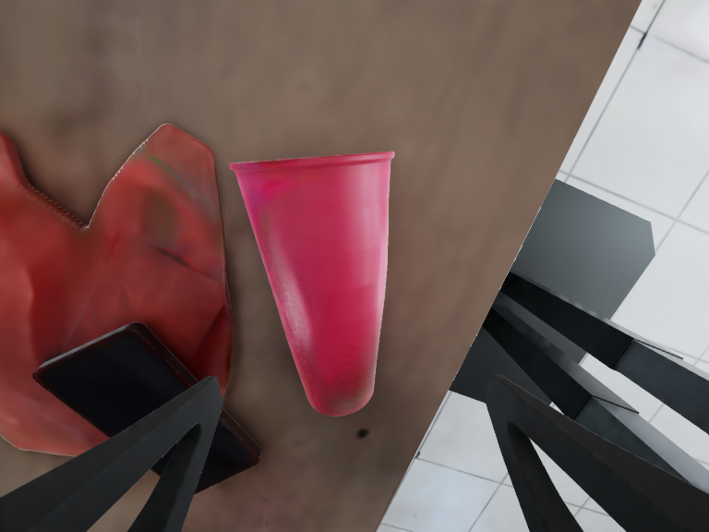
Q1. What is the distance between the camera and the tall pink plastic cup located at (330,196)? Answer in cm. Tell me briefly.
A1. About 12.5 centimetres.

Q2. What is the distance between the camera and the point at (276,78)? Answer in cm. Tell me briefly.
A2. About 18.3 centimetres.

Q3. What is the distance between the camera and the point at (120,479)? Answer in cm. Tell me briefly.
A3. About 6.1 centimetres.

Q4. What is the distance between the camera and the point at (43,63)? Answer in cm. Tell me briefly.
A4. About 18.1 centimetres.

